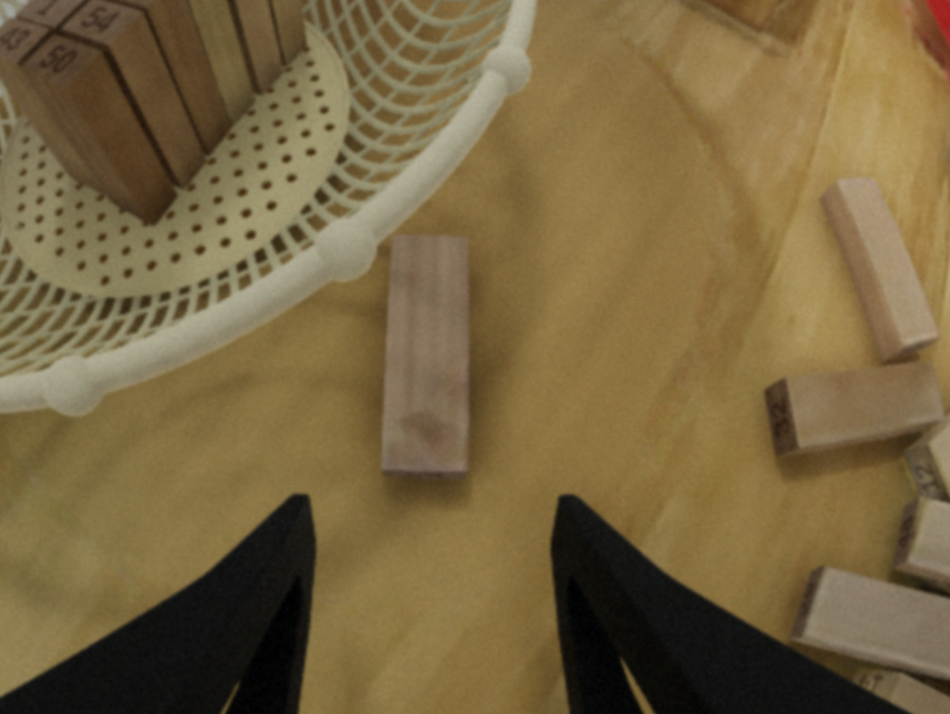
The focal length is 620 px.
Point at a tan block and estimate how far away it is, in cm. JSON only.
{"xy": [432, 398], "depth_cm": 15.5}
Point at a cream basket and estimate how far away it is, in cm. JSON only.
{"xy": [192, 247], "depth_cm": 18.2}
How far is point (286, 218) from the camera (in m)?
0.186
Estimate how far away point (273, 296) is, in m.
0.100
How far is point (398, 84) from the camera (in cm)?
19.0
